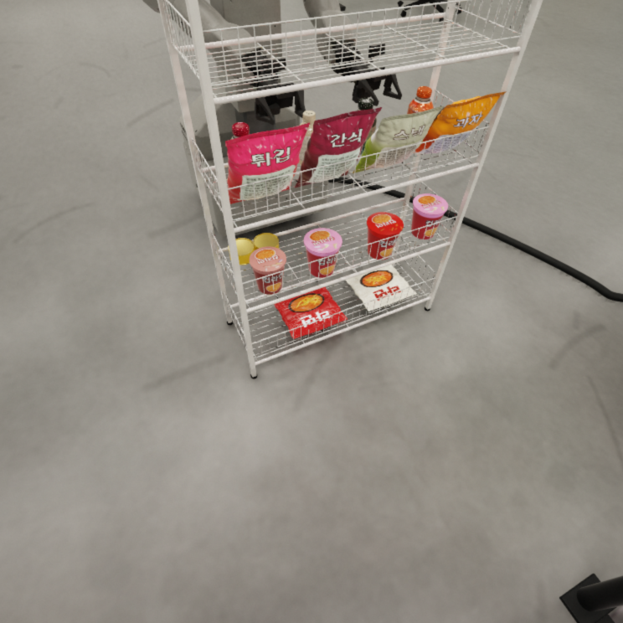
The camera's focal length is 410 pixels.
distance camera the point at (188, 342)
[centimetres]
About 142 cm.
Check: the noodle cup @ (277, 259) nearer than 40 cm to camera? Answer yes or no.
no
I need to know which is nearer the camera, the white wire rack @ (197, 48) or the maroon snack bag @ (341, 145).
I'd say the white wire rack.
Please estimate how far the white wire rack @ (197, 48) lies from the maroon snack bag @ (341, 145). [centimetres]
Somewhere around 33 cm.
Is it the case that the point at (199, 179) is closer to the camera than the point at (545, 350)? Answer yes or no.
yes
